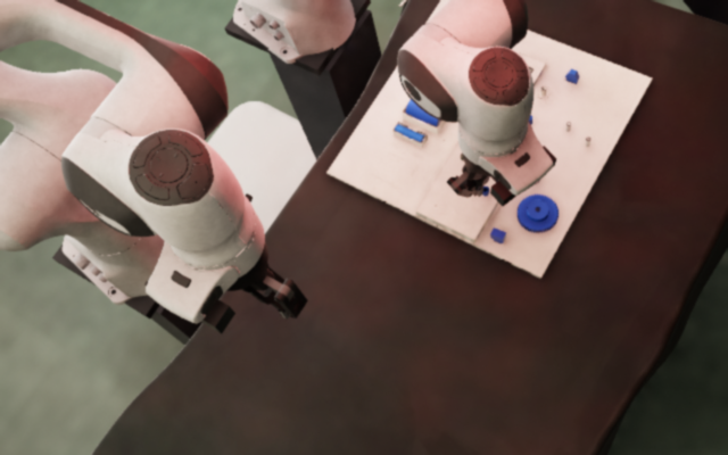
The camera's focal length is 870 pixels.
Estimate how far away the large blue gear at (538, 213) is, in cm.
127.3
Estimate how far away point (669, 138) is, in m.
1.348
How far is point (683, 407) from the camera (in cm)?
189.9
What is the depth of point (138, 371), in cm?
212.8
